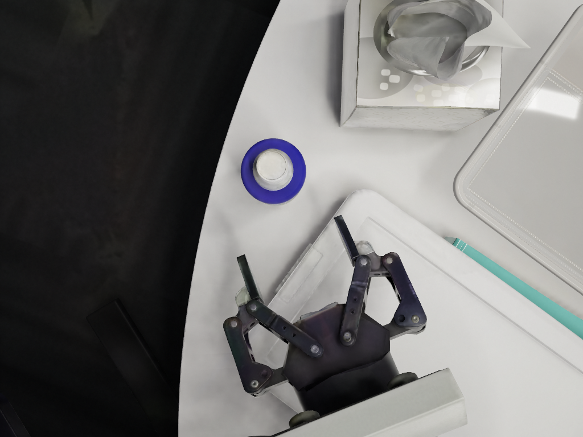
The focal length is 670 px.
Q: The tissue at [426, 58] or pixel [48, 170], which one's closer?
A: That would be the tissue at [426, 58].
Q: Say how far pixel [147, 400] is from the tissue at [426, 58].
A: Roughly 40.5 inches.
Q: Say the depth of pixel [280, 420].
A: I'd estimate 25.7 inches.
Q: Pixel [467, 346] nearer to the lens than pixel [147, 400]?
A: yes
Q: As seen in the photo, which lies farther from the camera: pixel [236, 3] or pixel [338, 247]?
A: It would be pixel [236, 3].
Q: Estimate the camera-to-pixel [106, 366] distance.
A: 54.0 inches from the camera.
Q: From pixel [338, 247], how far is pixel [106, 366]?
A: 36.3 inches
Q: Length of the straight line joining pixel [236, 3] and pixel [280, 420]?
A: Approximately 37.8 inches.
